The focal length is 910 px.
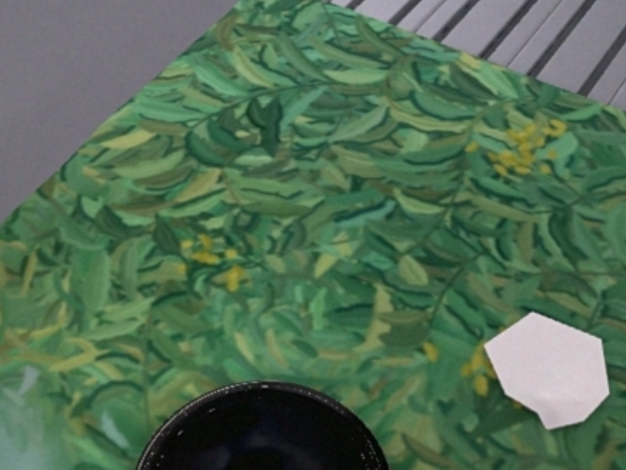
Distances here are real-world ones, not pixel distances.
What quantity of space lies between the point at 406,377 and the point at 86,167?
266mm

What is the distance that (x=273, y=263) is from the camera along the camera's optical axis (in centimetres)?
56.3

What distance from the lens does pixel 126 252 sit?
56.7cm

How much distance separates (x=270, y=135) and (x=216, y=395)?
0.743ft

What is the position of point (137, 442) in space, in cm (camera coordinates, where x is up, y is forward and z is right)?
(-11.0, 47.8, -9.3)

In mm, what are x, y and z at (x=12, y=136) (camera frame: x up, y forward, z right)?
(195, 1778, -593)

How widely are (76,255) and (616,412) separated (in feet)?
1.08

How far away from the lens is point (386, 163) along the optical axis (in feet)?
2.05

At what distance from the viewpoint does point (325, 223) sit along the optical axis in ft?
1.93

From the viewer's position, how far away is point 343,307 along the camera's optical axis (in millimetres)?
541

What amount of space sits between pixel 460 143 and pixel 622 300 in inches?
6.27

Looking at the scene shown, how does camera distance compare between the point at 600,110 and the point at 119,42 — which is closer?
the point at 600,110

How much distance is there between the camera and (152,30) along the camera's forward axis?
2.02 meters

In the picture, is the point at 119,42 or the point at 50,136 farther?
the point at 119,42

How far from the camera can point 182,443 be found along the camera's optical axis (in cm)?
46.9

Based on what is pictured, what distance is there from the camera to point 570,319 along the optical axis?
0.54 metres

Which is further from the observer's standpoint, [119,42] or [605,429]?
[119,42]
